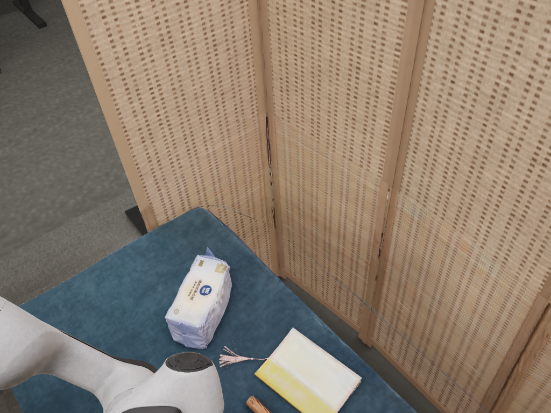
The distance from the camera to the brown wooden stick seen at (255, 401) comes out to 1.16m.
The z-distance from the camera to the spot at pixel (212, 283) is 1.31m.
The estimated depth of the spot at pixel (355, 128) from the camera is 1.41m.
